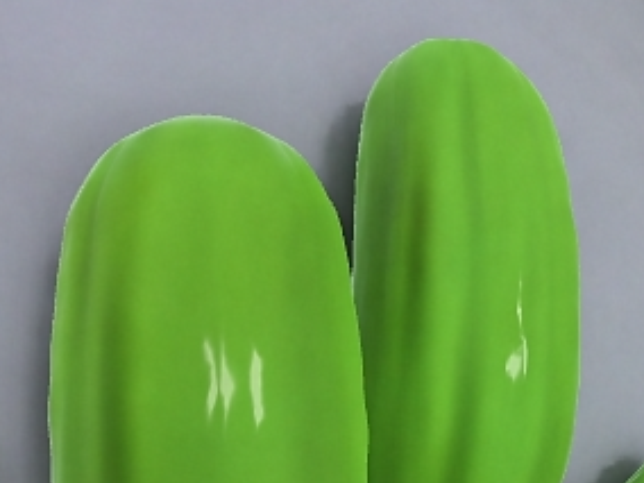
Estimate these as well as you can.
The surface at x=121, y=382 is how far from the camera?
7.1 cm.
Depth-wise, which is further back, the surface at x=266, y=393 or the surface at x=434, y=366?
The surface at x=434, y=366.
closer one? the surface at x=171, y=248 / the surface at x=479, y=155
The surface at x=171, y=248.
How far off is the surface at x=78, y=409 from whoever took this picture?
7.4 cm.
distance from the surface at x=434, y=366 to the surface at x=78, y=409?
5.8 cm.
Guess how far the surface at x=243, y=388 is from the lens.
7.3 cm.
